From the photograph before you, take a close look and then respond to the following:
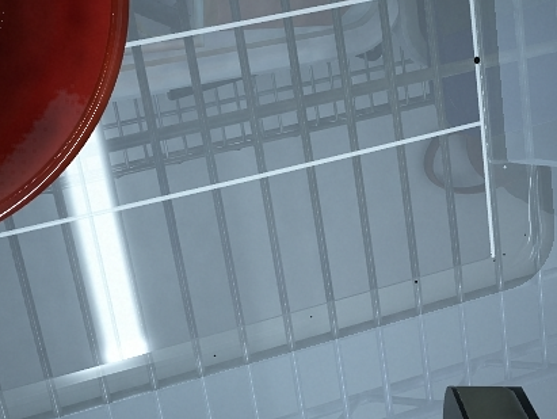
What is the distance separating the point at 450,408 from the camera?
0.098m

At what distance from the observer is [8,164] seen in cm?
33.4

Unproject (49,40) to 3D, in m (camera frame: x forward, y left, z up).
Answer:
(0.345, 0.078, 0.057)

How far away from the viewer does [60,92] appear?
0.337 meters

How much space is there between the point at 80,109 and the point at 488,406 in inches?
9.85

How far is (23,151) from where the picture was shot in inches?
13.18

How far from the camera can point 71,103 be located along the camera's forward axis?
33.0 cm

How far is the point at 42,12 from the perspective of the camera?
0.346 metres

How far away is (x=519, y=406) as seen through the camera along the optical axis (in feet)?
0.311

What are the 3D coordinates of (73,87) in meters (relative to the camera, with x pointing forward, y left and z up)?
(0.332, 0.067, 0.040)

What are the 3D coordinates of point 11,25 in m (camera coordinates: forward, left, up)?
(0.352, 0.093, 0.064)

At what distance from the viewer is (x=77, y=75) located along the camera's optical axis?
0.332m

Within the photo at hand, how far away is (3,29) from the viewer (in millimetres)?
353
